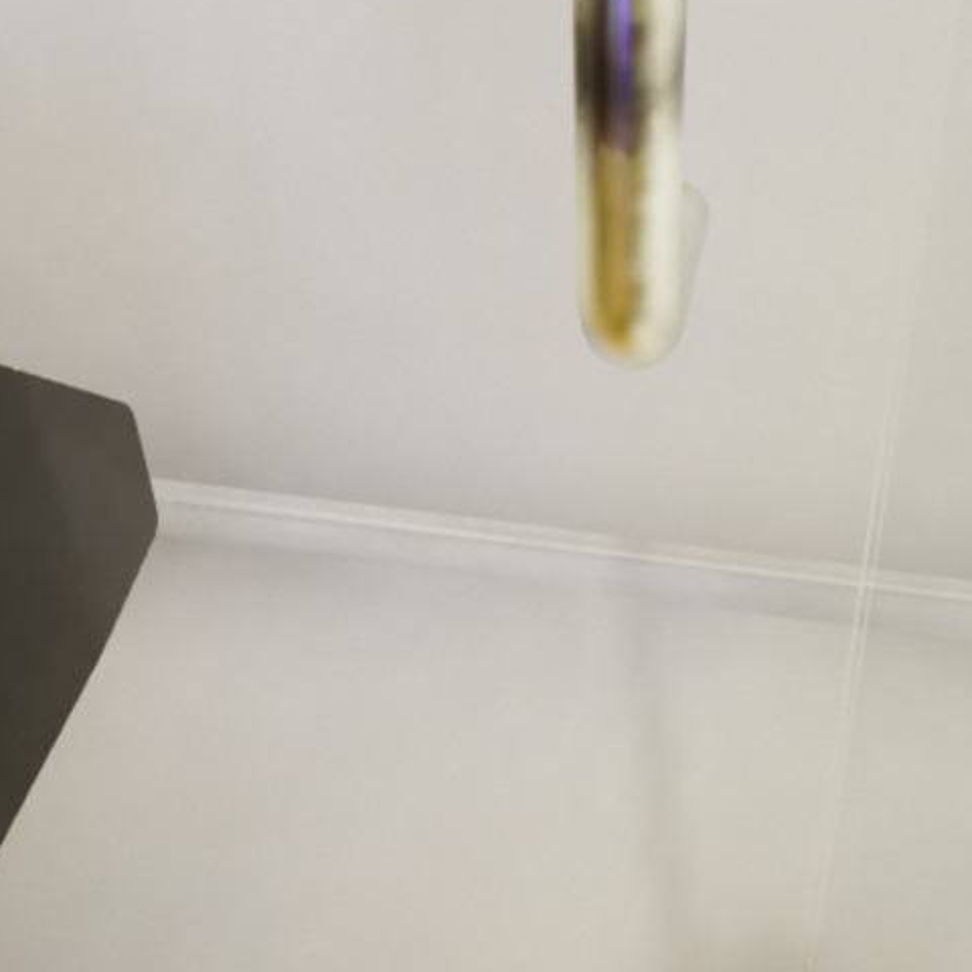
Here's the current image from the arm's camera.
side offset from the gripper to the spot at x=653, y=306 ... Right by 0.003 m.
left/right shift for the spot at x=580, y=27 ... Left by 0.009 m.
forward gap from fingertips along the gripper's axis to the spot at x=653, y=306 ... 0.131 m.
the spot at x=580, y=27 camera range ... 0.224 m.
